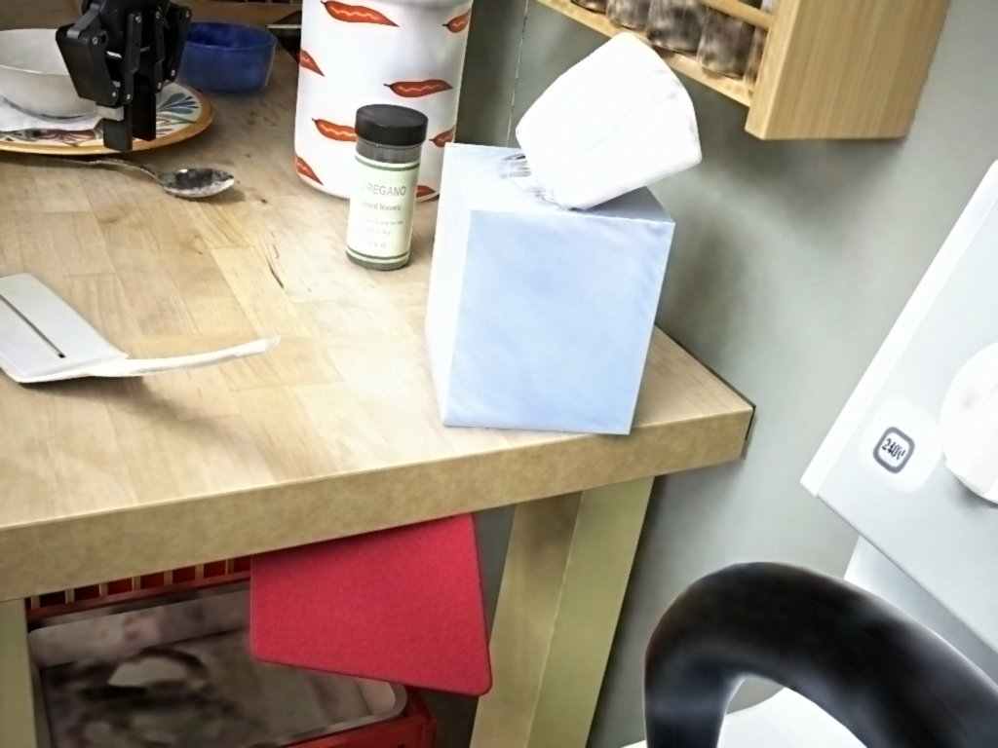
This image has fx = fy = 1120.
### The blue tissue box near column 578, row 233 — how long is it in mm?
About 208 mm.

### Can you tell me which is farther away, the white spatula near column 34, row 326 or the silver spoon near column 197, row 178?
The silver spoon.

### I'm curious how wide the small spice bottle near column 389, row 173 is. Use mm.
About 46 mm.

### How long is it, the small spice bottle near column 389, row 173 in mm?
About 93 mm.

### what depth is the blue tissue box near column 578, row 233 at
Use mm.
About 589 mm.

